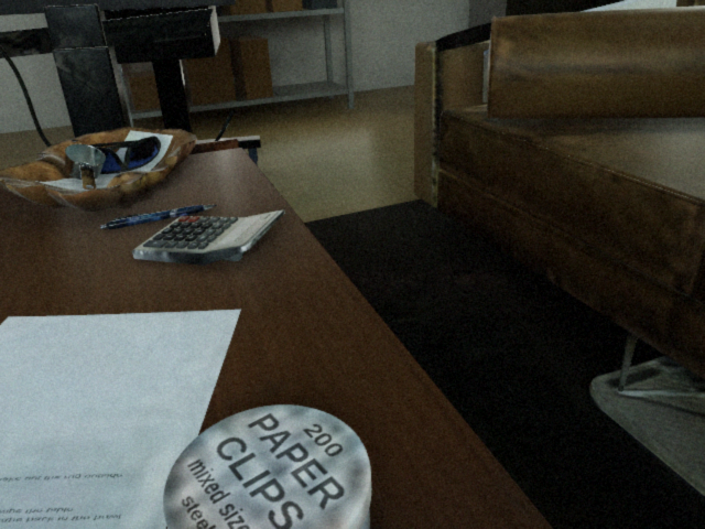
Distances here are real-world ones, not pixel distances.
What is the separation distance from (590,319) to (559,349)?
14.7 cm

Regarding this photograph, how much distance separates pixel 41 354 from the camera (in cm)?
46.4

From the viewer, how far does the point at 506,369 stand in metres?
1.06

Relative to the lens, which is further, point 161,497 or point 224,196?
point 224,196

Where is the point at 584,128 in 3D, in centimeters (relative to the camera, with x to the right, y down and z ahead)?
(38.7, -22.7, 93.9)

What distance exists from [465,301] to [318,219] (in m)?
0.63

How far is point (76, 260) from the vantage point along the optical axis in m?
0.62

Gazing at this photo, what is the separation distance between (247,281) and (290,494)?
310 mm

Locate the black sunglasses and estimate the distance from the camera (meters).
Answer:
(144, 148), 0.885 meters

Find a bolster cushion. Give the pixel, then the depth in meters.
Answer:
(621, 68), 0.870 meters

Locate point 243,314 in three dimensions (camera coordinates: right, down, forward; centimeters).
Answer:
(-9.8, 4.5, 50.7)

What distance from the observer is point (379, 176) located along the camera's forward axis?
213.1 centimetres

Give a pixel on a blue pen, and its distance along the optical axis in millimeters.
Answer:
(137, 220), 706 millimeters

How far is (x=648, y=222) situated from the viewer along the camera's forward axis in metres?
0.73

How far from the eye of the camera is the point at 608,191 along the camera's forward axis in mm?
777

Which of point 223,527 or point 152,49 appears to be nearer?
point 223,527

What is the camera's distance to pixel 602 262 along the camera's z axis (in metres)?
0.82

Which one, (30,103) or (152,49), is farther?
(152,49)

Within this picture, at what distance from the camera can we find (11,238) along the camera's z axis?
27.14 inches

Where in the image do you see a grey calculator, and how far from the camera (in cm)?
(238, 237), 60.4 cm

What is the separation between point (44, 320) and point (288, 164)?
1870 mm
